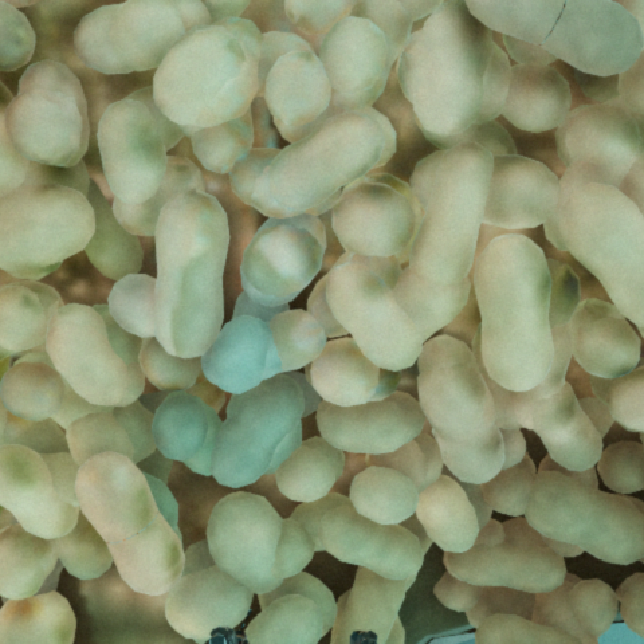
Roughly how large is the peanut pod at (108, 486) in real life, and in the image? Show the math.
True size: about 1.7 cm
Endpoints: (89, 458), (138, 531)
Size in the image = sqrt((138 - 89)^2 + (531 - 458)^2) = 88 px
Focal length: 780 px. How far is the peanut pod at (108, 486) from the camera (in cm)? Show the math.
Depth = focal length * true size / size in the image = 780 * 1.7 / 88 = 15.1 cm
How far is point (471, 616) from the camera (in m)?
0.198
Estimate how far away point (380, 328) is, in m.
0.143
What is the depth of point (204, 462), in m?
0.162
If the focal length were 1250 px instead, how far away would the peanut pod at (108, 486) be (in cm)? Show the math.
Depth = focal length * true size / size in the image = 1250 * 1.7 / 88 = 24.1 cm
